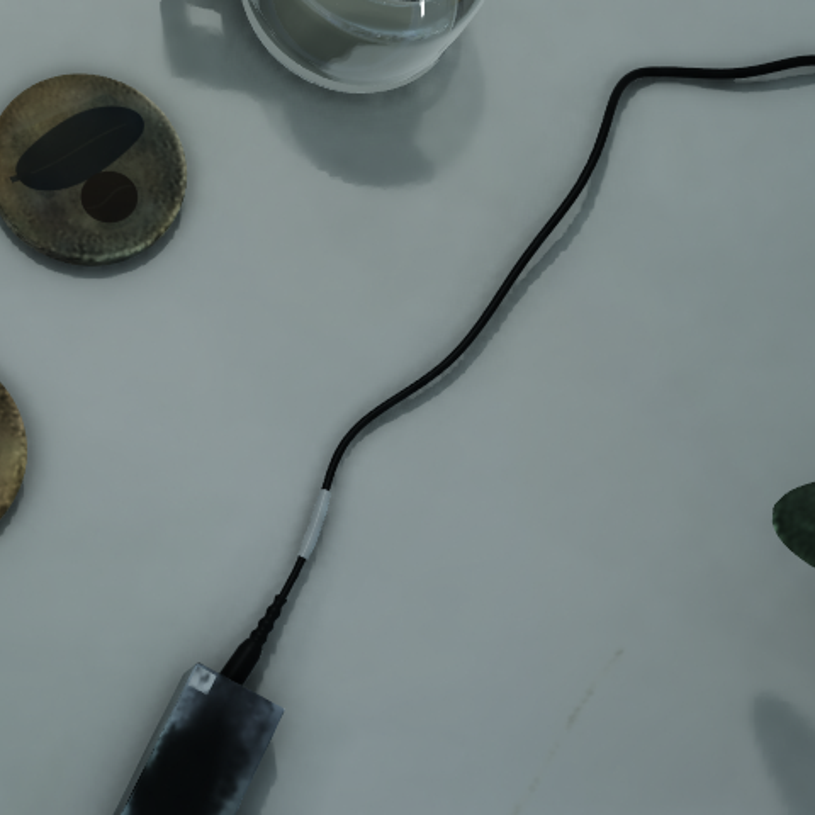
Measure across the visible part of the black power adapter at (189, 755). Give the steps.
True span ≈ 5.2 cm
Edges: (151, 736), (249, 785)
Span in the image = √((249 - 151)² + (785 - 736)²) = 110 px
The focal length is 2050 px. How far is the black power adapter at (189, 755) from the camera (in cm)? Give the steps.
Distance = focal length × true span / span in the image = 2050 × 5.2 / 110 = 96.9 cm
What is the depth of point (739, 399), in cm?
109.3
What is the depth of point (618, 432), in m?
1.070
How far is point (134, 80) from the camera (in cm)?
105.6
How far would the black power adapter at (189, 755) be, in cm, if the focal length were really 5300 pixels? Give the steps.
Distance = focal length × true span / span in the image = 5300 × 5.2 / 110 = 250.5 cm
